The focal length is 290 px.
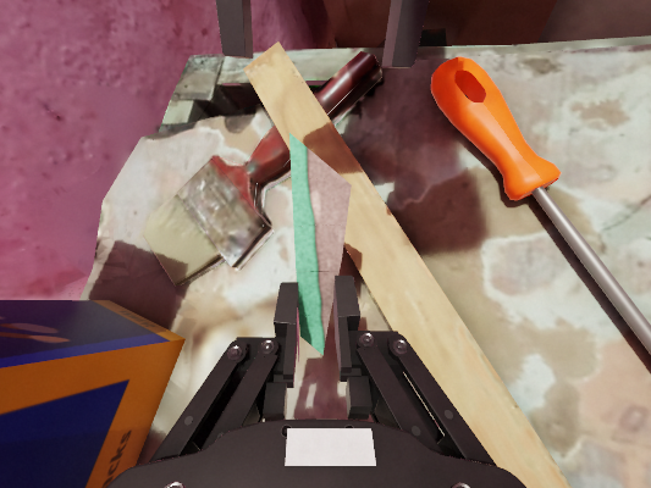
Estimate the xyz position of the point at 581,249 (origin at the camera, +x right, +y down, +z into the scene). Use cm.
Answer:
(13.6, 0.3, 15.8)

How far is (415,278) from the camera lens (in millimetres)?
175

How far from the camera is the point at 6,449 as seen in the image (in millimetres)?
135

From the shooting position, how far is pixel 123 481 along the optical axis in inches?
2.31

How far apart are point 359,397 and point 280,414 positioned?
2.3cm

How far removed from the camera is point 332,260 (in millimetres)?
115

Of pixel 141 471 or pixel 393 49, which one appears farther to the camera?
pixel 393 49

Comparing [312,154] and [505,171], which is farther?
[505,171]

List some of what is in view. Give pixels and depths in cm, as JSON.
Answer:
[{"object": "red handled paint brush", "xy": [194, 245], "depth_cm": 23.3}]

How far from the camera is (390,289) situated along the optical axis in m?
0.178

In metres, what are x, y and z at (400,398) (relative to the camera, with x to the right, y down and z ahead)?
(0.020, 0.042, 0.078)

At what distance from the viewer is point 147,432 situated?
22.2 cm

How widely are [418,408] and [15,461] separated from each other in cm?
20.4

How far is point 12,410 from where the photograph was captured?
0.133 metres

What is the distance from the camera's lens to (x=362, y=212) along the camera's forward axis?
0.625ft

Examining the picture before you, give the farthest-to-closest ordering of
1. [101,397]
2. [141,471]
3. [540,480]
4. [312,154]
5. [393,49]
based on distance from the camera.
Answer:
[101,397]
[540,480]
[312,154]
[393,49]
[141,471]

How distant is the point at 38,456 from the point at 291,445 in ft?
0.609
